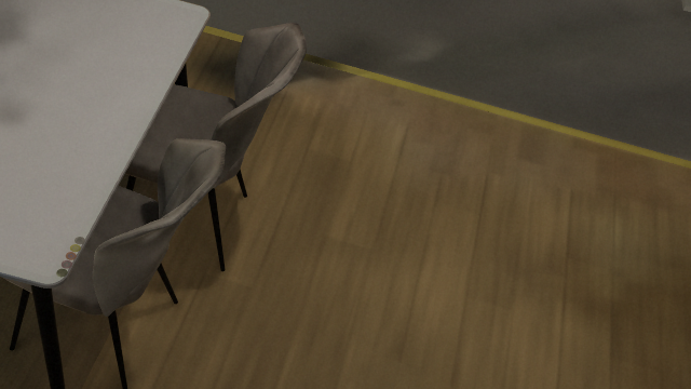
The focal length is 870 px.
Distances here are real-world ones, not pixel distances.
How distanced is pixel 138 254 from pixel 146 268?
0.135 m

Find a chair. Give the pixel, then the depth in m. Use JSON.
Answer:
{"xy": [140, 243], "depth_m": 2.298}

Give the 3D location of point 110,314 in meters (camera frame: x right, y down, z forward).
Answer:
(-0.698, 0.358, 2.595)

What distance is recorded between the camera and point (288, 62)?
8.891ft

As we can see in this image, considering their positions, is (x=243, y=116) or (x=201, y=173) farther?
(x=243, y=116)

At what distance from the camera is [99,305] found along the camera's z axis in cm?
243.3

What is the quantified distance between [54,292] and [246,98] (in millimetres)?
944

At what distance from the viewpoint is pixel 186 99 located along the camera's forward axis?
10.023 ft

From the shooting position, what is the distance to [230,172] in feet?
9.550

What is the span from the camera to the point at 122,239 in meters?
2.206

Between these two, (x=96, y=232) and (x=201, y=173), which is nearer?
(x=201, y=173)

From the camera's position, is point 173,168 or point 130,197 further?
point 130,197

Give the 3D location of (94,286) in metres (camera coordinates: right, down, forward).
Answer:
(-0.684, 0.252, 2.378)

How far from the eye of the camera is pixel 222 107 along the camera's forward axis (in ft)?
10.051

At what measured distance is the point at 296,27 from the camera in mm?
2776

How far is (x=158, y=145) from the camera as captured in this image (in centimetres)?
288.0

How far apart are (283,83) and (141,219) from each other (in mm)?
600

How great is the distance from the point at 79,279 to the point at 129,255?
0.249 m
